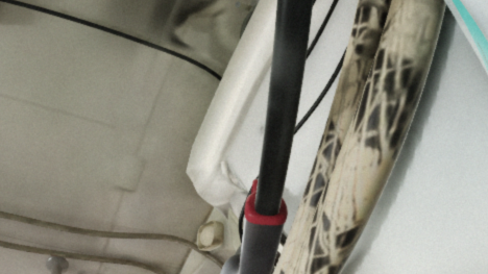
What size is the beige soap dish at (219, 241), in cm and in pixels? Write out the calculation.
Physical size ~ 6.9 cm
Edges: (210, 219), (210, 250)
Apparent size = 250 - 219 = 31 px
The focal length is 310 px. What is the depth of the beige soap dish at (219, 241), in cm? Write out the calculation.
Depth = focal length * physical size / apparent size = 310 * 6.9 / 31 = 69.0 cm
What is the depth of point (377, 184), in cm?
21.1
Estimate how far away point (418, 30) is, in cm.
18.1
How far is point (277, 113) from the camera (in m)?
0.221
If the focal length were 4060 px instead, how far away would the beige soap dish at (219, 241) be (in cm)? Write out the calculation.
Depth = focal length * physical size / apparent size = 4060 * 6.9 / 31 = 903.7 cm
